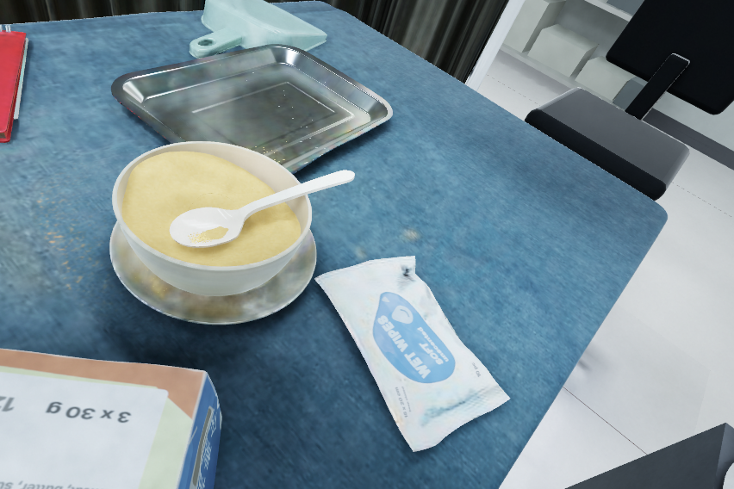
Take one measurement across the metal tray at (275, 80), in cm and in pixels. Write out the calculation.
Real size ≈ 23.4 cm
Edge pixels: (137, 70), (370, 130)
Apparent size = √((370 − 137)² + (130 − 70)²) = 241 px
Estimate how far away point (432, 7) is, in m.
0.734
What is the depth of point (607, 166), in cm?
120.7
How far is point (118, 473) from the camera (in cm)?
17.0
